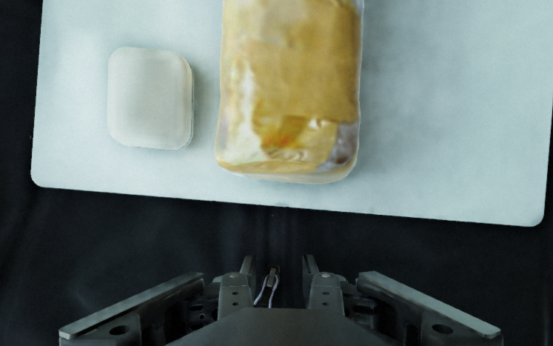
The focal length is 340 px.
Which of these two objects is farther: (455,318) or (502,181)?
(502,181)

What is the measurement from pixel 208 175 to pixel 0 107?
13.4cm

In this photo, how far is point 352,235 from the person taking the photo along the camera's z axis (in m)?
0.220

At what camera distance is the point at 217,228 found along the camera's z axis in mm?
212

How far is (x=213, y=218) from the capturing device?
0.212 meters

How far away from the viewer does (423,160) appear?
19.8 centimetres

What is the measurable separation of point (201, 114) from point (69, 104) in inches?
3.04

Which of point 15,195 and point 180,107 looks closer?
point 180,107

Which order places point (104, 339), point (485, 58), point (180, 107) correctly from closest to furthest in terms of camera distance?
point (104, 339)
point (180, 107)
point (485, 58)

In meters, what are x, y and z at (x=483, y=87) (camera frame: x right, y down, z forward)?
(0.121, -0.050, 0.197)

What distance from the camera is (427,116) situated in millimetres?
197

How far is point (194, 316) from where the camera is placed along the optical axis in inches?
5.55

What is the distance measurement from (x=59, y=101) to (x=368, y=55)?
0.182 meters

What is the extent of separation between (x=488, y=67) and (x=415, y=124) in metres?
0.054

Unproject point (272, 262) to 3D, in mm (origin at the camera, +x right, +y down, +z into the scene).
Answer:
(-2, 55, 210)

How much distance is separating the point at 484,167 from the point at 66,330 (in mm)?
214

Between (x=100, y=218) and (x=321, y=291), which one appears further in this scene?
(x=100, y=218)

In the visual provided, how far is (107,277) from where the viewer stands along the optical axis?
0.195 m

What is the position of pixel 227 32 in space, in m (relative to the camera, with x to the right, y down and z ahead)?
(-0.020, -0.059, 0.141)

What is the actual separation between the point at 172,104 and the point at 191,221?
0.072 meters

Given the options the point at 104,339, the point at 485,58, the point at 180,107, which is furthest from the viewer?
the point at 485,58

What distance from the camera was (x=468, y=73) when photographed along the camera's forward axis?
19.7 cm

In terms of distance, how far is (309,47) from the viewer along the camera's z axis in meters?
0.136
